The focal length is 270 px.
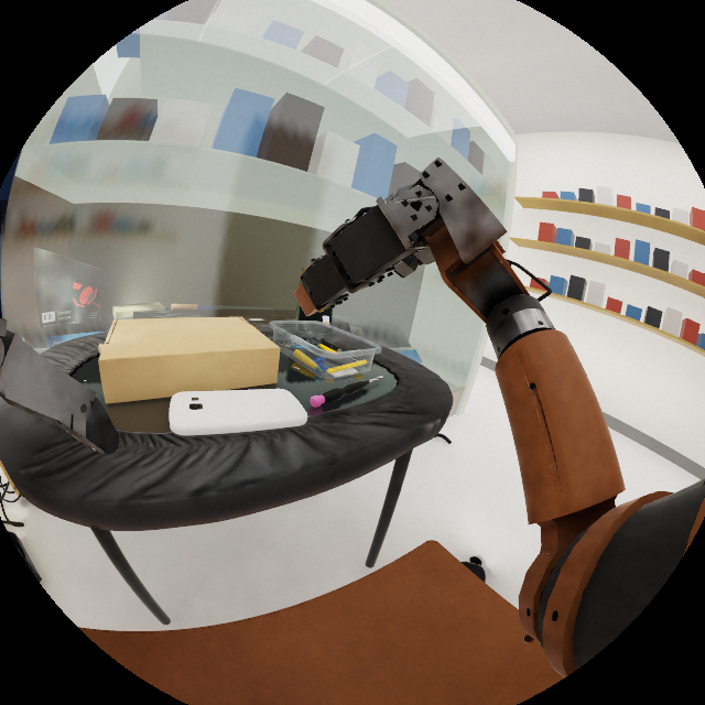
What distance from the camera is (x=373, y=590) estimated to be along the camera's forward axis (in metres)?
0.17

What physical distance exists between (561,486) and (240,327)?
0.36 metres

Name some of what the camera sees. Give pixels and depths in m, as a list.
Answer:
- clear plastic tool tray (359, 354): 0.355 m
- brown cardboard box (202, 359): 0.233 m
- small screwdriver (315, 403): 0.267 m
- white back cover (283, 408): 0.235 m

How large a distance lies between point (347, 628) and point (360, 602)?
0.098 ft

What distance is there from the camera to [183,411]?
0.612 feet

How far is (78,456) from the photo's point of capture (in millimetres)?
105

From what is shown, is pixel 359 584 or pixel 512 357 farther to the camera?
pixel 359 584

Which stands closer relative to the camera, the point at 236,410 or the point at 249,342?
the point at 236,410

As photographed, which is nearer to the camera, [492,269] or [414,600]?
[492,269]

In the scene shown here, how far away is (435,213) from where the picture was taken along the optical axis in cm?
12.0

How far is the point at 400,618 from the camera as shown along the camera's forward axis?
0.14 metres

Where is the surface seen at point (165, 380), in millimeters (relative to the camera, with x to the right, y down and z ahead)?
(-178, 27, 212)

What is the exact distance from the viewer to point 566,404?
0.288 ft

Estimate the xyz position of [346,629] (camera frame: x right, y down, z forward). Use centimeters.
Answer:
(-0.5, 22.0, 13.1)

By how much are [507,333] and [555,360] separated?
0.117ft

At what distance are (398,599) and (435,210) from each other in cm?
29.4

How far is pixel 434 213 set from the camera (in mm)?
121

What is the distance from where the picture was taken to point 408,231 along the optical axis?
0.13 meters
